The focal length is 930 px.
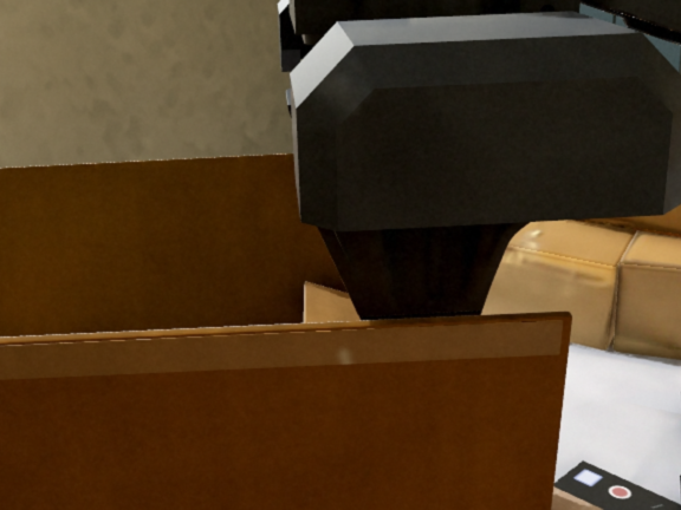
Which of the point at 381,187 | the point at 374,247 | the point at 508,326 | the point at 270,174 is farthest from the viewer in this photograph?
the point at 270,174

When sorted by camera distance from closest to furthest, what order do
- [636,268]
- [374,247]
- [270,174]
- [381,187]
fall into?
[381,187]
[374,247]
[270,174]
[636,268]

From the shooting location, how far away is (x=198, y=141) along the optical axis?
7.143 ft

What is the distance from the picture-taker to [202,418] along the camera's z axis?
18.8 cm

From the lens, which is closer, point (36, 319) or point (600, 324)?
point (36, 319)

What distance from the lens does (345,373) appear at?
183mm

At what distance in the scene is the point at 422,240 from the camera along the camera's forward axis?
20.6 centimetres

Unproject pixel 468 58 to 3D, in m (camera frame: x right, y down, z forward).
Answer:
(0.019, -0.029, 0.139)

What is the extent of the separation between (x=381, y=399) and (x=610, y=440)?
0.325 m

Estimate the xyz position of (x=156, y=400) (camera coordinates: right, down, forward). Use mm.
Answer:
(-37, 29, 185)

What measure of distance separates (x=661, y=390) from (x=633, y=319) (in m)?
0.048

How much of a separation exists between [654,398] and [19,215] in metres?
0.360

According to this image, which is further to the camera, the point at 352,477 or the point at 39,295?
the point at 39,295

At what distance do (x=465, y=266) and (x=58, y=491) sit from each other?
10.1 centimetres

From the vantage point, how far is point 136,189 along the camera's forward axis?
306 mm

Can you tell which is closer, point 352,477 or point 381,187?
point 381,187

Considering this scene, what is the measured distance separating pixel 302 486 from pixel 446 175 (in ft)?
0.285

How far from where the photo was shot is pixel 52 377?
0.593 ft

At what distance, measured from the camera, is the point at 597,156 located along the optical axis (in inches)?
5.60

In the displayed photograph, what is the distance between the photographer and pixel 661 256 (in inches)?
21.64

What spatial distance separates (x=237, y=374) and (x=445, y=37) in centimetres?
7.8

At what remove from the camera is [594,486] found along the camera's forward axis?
0.414 m

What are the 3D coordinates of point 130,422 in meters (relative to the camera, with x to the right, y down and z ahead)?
(-0.042, 0.034, 0.187)
